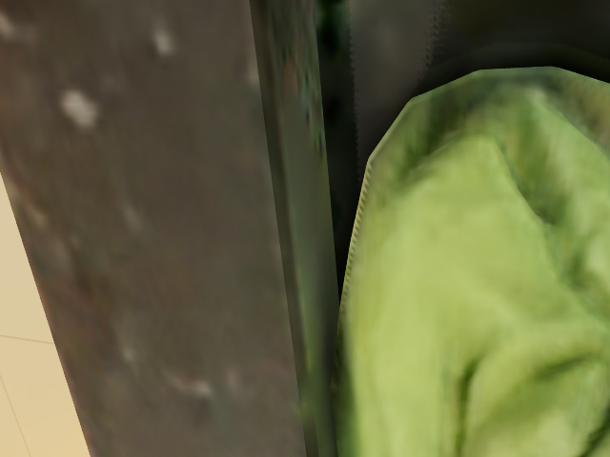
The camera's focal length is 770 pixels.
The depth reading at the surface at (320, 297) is 4.6 inches.
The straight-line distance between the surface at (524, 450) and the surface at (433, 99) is 2.3 inches.
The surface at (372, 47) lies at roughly 4.1 inches from the camera.
